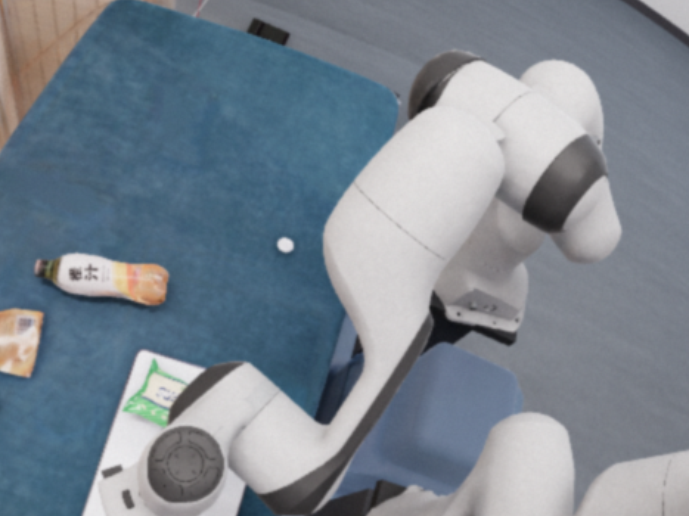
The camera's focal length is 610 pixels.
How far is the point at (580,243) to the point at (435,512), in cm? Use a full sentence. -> The point at (580,243) and the point at (435,512) sit about 40.7cm from each other.
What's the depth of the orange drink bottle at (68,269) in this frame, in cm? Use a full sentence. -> The estimated depth of the orange drink bottle at (68,269) from the camera is 85.8cm.
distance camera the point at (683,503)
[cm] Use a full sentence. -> The image puts the point at (683,503) at a depth of 42.7cm.
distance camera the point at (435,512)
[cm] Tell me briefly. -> The point at (435,512) is at a depth of 70.7cm.
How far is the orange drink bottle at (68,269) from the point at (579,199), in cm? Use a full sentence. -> Measured in 3D, the distance from the orange drink bottle at (68,269) to the point at (579,199) is 71.8cm.
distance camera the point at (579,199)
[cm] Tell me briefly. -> The point at (579,199) lies at roughly 52.3cm from the camera.
